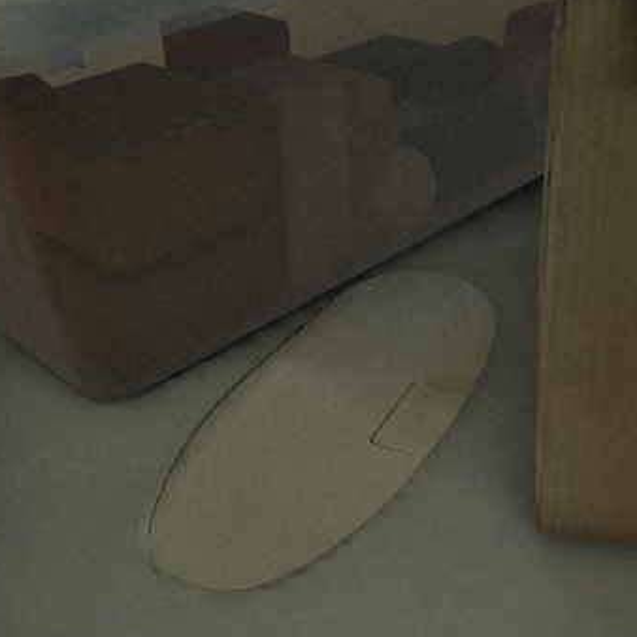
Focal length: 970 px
[request] Which one is more distant from the lens: point (16, 40) or point (481, 375)? Answer in a sentence.
[reply] That's point (481, 375).
[request] Which is nearer in depth, the lidded plastic bin at (221, 146) or point (600, 129)? Answer in a sentence.
[reply] Point (600, 129) is in front.
[request] Let me know the depth of the oval card at (294, 470). Tell me briefly.
[reply] 247 millimetres.
[request] Please tell me the depth of point (613, 264) as seen from the camera. Tell me briefly.
[reply] Estimated at 185 millimetres.
[request] How far does the camera sit from point (362, 602)? Answer in a sentence.
[reply] It's about 212 millimetres away.
[request] Report the depth value at point (530, 538). Tell me briefly.
[reply] 225 millimetres from the camera.
[request] What's the camera depth reading for point (394, 336)? Tell me briefly.
[reply] 296 millimetres from the camera.
